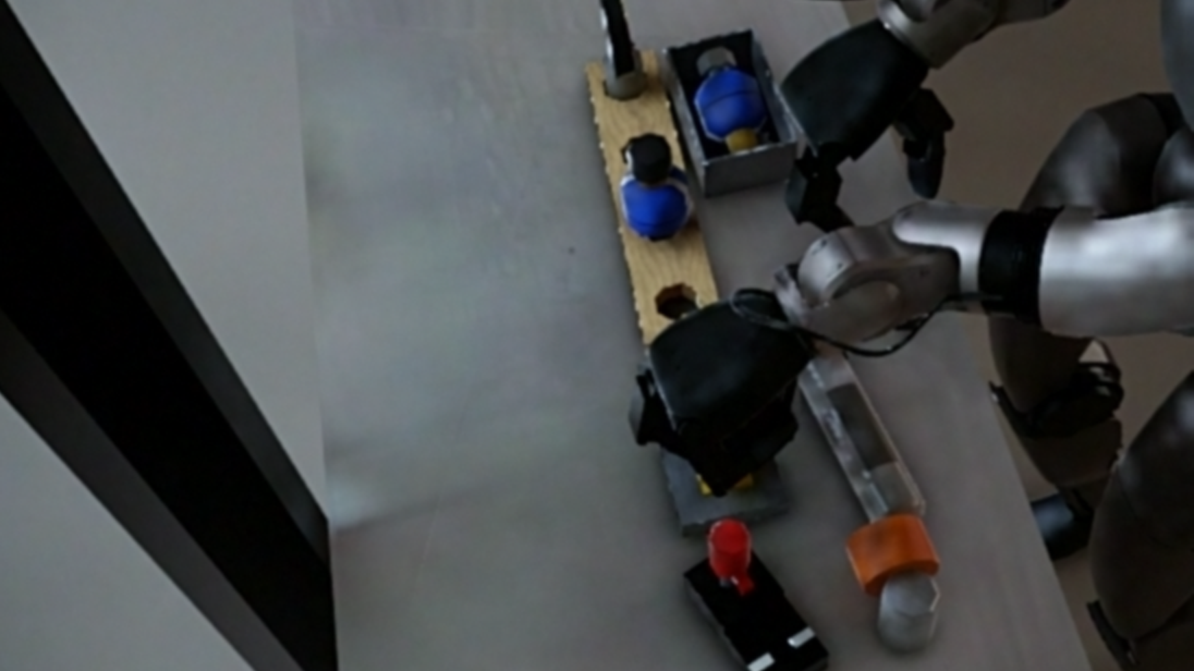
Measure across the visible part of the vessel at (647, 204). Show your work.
Actual size: about 4.6 cm
Edge pixels: (622, 208), (688, 200)
Apparent size = sqrt((688 - 622)^2 + (208 - 200)^2) = 66 px
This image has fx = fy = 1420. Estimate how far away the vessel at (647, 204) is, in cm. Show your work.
Distance = focal length * actual size / apparent size = 1420 * 4.6 / 66 = 99.0 cm
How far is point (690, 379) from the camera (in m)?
0.810
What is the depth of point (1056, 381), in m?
1.289
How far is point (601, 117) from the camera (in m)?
1.096
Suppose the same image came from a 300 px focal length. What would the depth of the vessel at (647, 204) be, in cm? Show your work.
Distance = focal length * actual size / apparent size = 300 * 4.6 / 66 = 20.9 cm
